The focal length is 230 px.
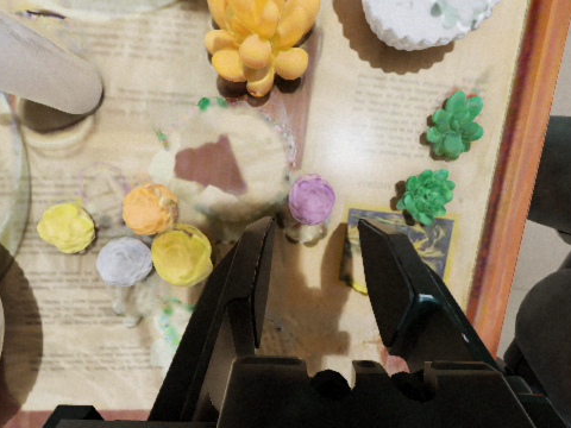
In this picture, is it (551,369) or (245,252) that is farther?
(551,369)

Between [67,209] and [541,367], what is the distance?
1.088 ft

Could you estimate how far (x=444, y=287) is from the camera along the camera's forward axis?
66 millimetres

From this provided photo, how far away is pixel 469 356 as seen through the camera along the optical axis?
0.044m

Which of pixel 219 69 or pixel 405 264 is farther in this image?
pixel 219 69

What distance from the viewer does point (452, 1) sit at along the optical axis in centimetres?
9.8

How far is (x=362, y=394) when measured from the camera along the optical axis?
0.086 feet

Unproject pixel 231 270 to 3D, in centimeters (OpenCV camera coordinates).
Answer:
(-1.4, 1.6, 6.5)

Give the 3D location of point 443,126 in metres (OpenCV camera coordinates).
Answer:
(0.080, -0.044, 0.113)

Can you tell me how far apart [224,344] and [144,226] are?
89 mm

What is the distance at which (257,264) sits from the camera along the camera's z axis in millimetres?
68

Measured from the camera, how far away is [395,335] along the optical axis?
66 millimetres

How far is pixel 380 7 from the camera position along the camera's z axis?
100 millimetres

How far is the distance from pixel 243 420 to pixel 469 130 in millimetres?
148

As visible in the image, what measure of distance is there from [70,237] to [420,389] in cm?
16.4

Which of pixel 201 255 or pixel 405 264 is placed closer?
pixel 405 264

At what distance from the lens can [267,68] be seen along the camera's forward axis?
4.62 inches
